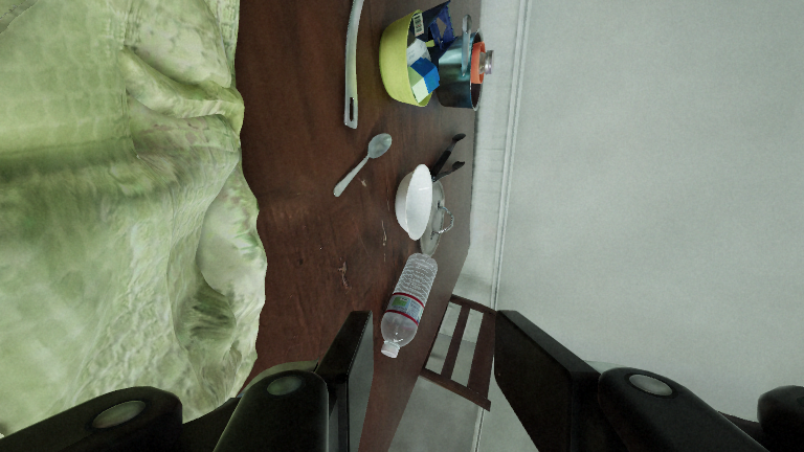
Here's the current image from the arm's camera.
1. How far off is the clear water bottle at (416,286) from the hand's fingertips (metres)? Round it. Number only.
0.44
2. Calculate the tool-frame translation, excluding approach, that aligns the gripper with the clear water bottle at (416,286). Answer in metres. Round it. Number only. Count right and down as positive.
[0.02, 0.09]
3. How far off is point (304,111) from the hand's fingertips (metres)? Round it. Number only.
0.26
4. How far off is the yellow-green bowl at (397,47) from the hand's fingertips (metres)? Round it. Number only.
0.38
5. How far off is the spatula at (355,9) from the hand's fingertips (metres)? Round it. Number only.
0.36
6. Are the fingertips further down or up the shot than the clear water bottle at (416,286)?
down
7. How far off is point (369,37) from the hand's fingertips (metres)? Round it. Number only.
0.39
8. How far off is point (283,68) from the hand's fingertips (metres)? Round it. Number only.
0.26
